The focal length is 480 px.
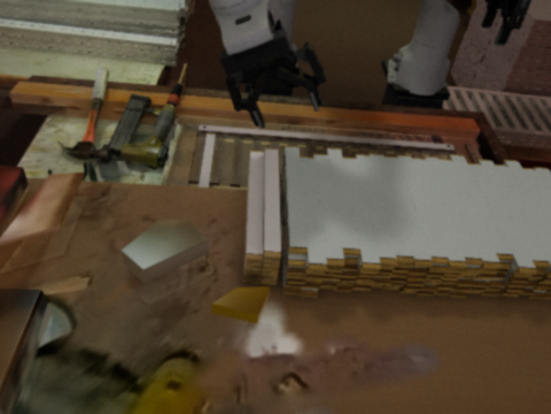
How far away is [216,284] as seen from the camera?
2.200 ft

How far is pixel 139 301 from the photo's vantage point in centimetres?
63.6

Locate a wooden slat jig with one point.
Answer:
(188,145)

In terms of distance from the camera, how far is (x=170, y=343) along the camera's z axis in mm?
597

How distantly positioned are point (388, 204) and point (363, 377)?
264 mm

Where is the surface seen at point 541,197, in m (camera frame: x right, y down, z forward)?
(0.427, -0.016, 0.788)

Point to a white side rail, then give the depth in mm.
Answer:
(365, 144), 1266 mm

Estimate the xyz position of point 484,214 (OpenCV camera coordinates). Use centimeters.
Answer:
(31.8, 1.1, 74.2)

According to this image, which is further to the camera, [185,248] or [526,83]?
[526,83]

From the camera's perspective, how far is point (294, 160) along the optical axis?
0.791m

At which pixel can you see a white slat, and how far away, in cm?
(250, 253), 64.5 cm

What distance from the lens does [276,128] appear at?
1.265m

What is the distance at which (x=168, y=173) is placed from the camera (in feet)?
3.564

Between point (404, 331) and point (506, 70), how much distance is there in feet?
5.296

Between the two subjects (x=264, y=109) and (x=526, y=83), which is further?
(x=526, y=83)

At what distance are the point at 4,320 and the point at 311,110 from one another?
942 millimetres

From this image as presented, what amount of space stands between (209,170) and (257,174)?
1.186ft

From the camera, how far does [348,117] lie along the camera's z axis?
1289 mm

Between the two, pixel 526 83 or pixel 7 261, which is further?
pixel 526 83

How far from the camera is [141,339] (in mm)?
595
